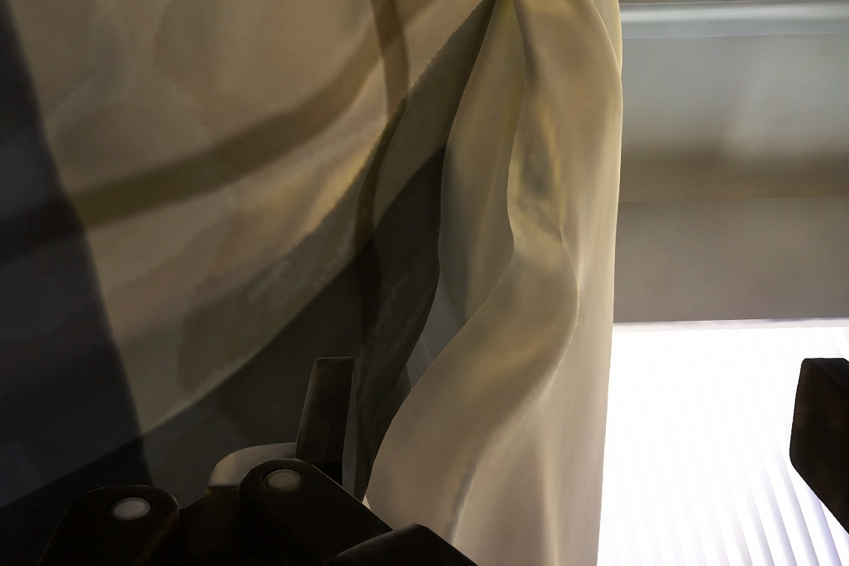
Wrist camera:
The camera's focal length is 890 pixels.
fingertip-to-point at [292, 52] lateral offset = Left by 2 in.
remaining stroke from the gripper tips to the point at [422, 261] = 5 in.
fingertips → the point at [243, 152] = 3 in.
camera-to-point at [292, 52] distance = 7 in.
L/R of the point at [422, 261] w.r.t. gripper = Left.
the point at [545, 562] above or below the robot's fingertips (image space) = Below.
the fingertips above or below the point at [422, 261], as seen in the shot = Below.
